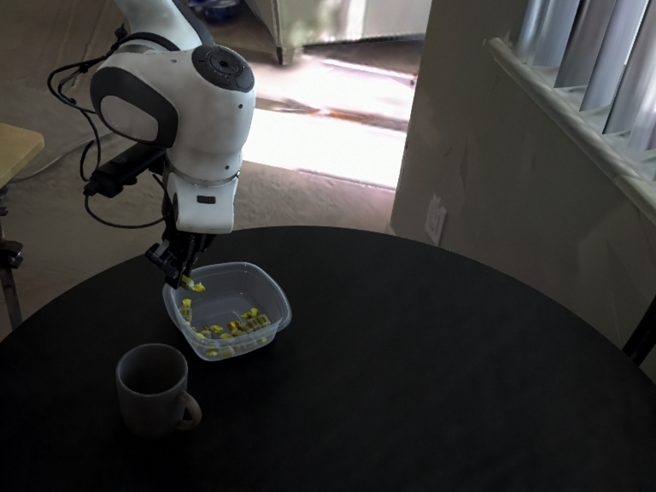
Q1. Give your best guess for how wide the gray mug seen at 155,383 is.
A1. 8.8cm

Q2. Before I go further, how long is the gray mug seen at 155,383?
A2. 12.5cm

